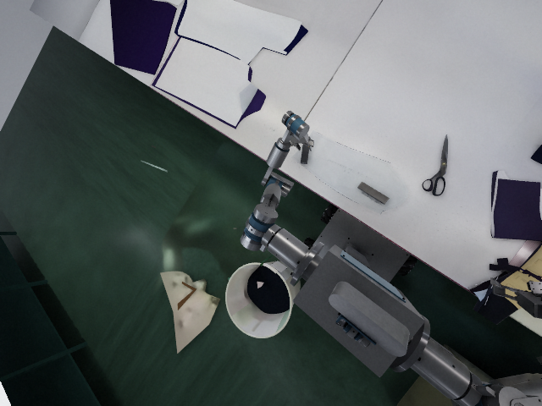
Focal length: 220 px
Tell me the distance from the viewpoint to the dark weight bar located at (x=366, y=187).
A: 0.765m
B: 1.113m
B: 1.113m
How far into the scene is the spot at (x=417, y=69), counting from the camera?
A: 2.386m
B: 1.122m
B: 1.122m
Distance from the dark weight bar located at (x=366, y=187) to the dark purple fabric located at (x=140, y=20)?
A: 3.278m
B: 2.274m
B: 2.274m
